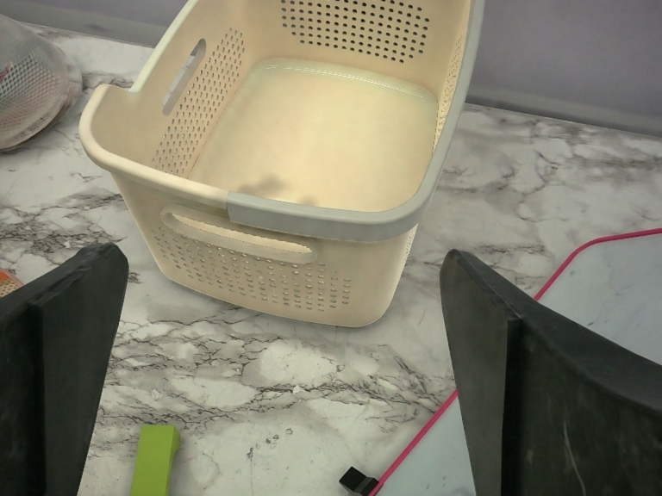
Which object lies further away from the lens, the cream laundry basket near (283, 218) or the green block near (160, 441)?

green block

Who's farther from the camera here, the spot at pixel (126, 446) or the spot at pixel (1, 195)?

spot at pixel (1, 195)

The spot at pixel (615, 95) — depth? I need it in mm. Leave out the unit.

717

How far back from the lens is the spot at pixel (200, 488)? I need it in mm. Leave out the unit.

487

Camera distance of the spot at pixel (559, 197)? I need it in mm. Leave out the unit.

656

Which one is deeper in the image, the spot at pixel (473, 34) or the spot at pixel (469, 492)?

spot at pixel (473, 34)

